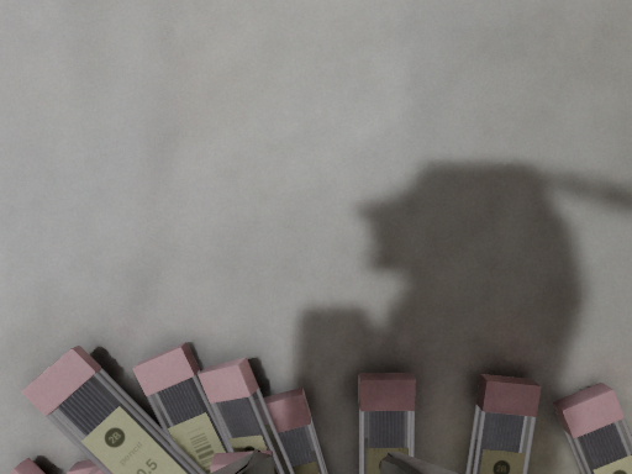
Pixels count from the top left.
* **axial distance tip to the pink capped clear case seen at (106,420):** 1.8 cm.
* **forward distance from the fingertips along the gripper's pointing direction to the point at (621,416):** 2.3 cm.
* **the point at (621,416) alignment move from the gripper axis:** 9.8 cm to the right, then 1.2 cm down.
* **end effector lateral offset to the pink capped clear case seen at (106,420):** 6.8 cm to the left.
